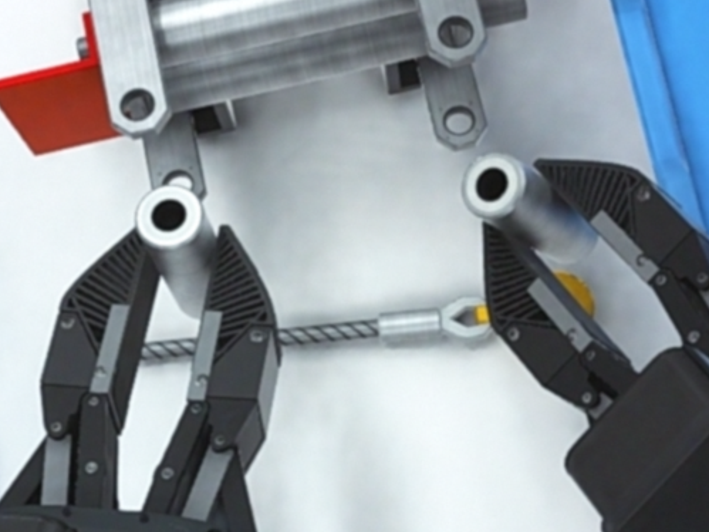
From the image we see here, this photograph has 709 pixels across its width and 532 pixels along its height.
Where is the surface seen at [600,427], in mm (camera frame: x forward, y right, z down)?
(397, 59, 38)

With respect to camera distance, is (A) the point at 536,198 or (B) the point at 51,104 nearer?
(A) the point at 536,198

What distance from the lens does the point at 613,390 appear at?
0.561 meters

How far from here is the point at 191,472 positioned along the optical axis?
1.792ft

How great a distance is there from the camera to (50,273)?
764mm

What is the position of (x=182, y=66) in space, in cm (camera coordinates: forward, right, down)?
(63.4, -6.5, -7.6)

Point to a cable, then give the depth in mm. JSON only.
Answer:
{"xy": [408, 330], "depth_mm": 731}

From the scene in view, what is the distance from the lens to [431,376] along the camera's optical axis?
0.736 meters

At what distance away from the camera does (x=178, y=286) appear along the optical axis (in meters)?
0.602

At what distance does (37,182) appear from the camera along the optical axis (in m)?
0.778

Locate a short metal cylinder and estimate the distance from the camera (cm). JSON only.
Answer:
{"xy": [516, 209], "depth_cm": 56.9}

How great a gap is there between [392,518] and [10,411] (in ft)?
0.580

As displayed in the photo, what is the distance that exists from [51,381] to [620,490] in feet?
0.784

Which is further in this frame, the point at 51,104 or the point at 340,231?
the point at 340,231

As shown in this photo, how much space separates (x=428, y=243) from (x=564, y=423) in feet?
0.334

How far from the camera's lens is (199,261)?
0.585m

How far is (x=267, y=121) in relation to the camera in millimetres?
779

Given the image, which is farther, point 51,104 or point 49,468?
point 51,104

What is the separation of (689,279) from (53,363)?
0.699 feet
